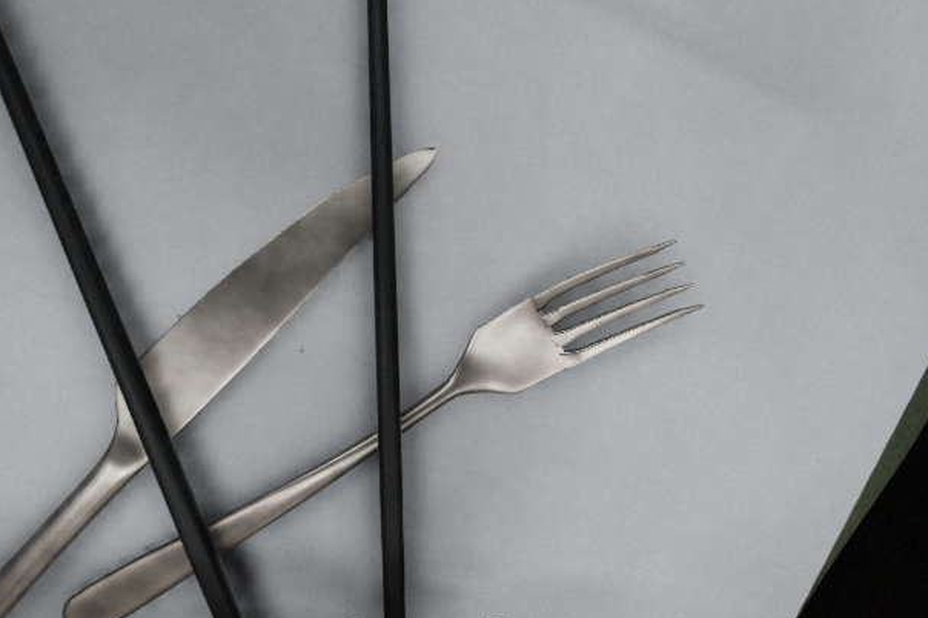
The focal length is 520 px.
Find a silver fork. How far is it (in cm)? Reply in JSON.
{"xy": [492, 360], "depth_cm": 15.1}
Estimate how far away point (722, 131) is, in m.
0.150
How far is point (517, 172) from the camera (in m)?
0.142
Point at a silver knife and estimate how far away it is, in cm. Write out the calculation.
Pixel: (238, 312)
Endpoints: (233, 269), (285, 321)
Apparent size = √((285 − 233)² + (321 − 269)²) = 74 px
Actual size ≈ 1.9 cm
Distance = focal length × actual size ÷ apparent size = 520 × 1.9 ÷ 74 = 13.4 cm
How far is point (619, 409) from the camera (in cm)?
16.6
